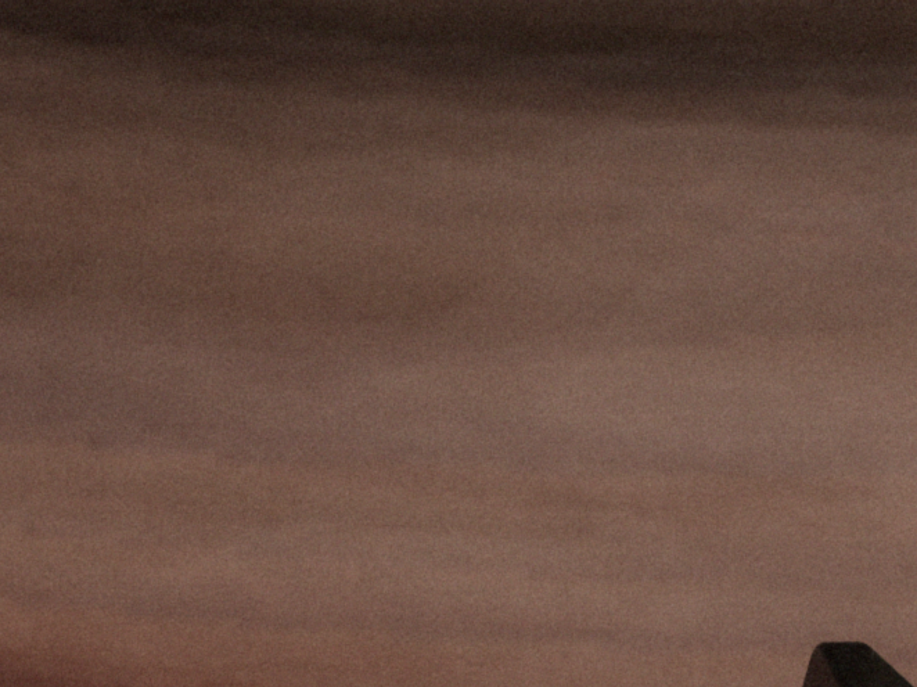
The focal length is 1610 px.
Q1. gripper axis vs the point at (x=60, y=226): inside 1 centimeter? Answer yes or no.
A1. no

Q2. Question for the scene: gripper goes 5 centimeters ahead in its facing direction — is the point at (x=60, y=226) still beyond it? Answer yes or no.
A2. yes

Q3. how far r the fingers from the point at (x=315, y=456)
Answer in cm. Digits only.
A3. 8.6

